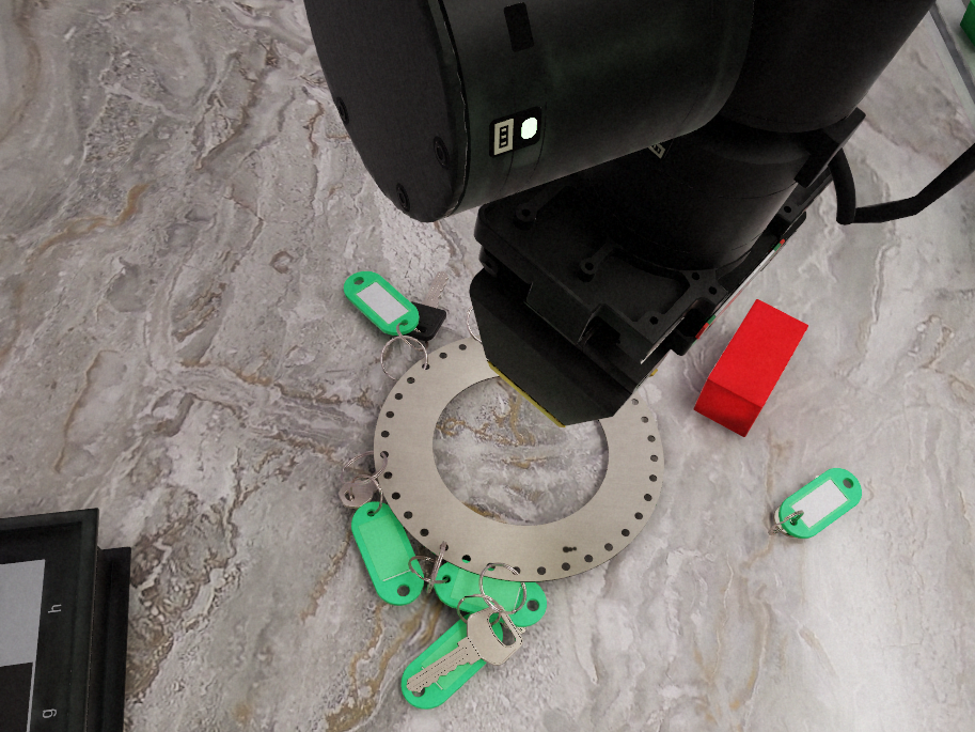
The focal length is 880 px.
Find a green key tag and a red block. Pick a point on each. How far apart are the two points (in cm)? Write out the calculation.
Green key tag: pixel (817, 508), depth ≈ 42.6 cm
Red block: pixel (766, 333), depth ≈ 44.1 cm
Gap across the image ≈ 8.9 cm
Depth gap = 44.1 - 42.6 = 1.5 cm
Straight-line distance = sqrt(gap across the image^2 + depth gap^2) = sqrt(8.9^2 + 1.5^2) = 9.0 cm
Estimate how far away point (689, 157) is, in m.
0.203
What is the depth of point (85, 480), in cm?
40.2
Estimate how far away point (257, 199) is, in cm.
49.1
